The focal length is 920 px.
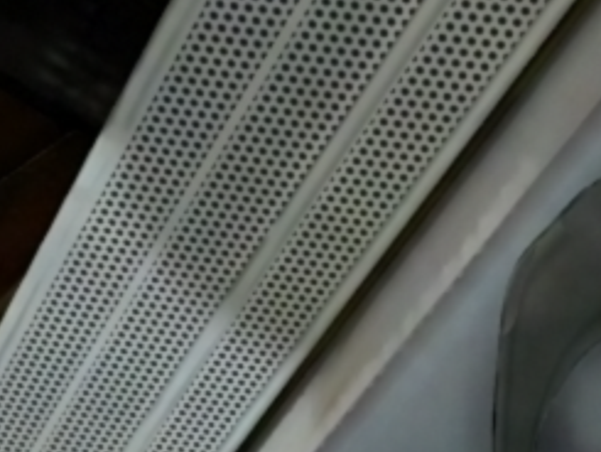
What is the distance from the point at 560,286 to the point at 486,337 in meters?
0.019

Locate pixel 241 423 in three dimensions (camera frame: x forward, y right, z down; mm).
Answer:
(432, -24, 88)

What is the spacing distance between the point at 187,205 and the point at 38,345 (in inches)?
4.25

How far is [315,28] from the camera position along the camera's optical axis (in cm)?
33.0

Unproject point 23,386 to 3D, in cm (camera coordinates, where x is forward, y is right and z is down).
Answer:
(45.5, -12.1, 7.2)

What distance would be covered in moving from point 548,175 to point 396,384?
0.172 feet

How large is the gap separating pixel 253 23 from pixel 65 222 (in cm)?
12.4

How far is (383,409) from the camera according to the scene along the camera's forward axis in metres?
0.181

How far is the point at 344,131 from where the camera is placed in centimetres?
34.7

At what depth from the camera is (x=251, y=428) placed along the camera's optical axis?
0.432 metres

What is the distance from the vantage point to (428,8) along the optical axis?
1.031ft

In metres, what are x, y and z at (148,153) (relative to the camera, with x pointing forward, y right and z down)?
(0.376, -0.057, -0.029)

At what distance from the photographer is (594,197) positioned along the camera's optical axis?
14.6cm

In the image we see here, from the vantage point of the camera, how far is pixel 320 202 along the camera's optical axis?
36.5 cm

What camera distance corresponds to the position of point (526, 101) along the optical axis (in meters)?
0.324

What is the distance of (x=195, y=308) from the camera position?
0.407 m
